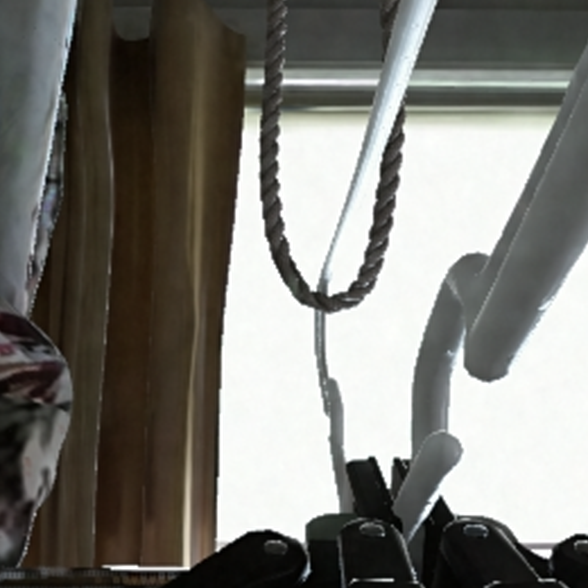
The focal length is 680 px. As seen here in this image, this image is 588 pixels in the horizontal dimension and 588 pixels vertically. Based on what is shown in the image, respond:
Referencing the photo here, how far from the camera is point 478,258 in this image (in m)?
0.093

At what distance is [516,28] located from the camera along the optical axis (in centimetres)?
145.8

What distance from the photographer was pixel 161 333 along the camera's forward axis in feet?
3.392

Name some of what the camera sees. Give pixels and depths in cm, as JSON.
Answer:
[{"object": "grey rope", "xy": [372, 258], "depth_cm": 36.3}]

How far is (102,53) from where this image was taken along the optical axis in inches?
47.58

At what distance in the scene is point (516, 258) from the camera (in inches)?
2.83

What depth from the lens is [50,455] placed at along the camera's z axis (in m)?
0.327
